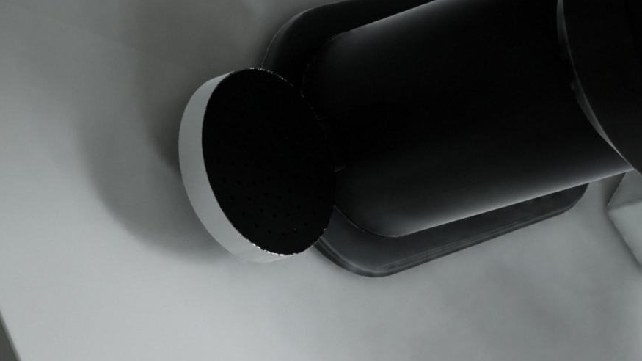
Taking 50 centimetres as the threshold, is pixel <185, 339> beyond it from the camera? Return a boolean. true
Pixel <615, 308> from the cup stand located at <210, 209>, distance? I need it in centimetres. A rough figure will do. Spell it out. thirty-five centimetres
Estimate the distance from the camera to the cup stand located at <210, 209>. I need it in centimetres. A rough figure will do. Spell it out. one hundred eighteen centimetres
